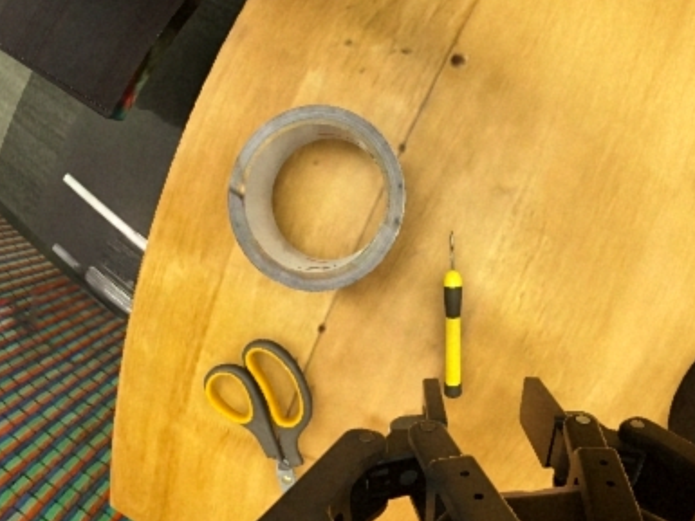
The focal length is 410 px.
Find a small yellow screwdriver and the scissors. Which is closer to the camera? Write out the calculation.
Small yellow screwdriver: pixel (455, 280), depth ≈ 24.9 cm
Scissors: pixel (260, 420), depth ≈ 27.8 cm
Compare the depths: 24.9 < 27.8
Answer: small yellow screwdriver
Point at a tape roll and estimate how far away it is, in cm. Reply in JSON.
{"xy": [242, 182], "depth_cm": 19.8}
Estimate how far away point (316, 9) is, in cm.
21.2
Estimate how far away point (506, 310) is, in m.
0.27
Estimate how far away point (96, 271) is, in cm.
102.5
